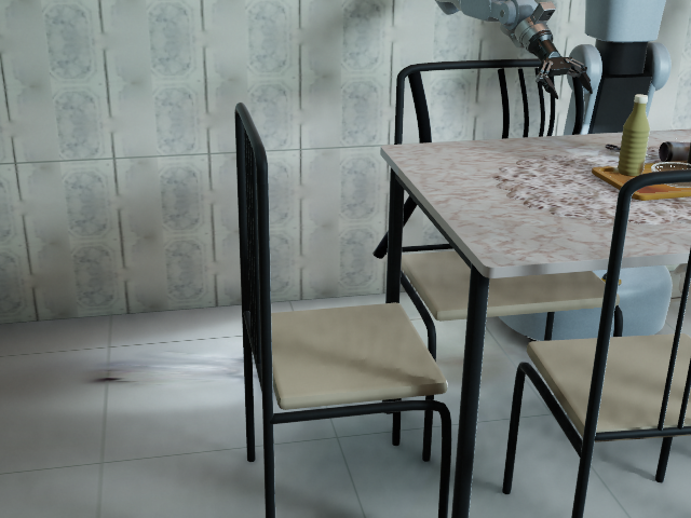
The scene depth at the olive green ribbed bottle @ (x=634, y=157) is 2.03 meters.
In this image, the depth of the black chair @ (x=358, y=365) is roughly 1.92 meters.
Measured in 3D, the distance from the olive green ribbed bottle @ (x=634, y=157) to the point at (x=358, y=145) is 1.15 meters.
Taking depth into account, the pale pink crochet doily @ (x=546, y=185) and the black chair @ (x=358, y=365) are 0.59 meters apart.
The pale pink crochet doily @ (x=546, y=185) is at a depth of 2.01 meters.
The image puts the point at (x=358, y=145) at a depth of 3.00 meters.
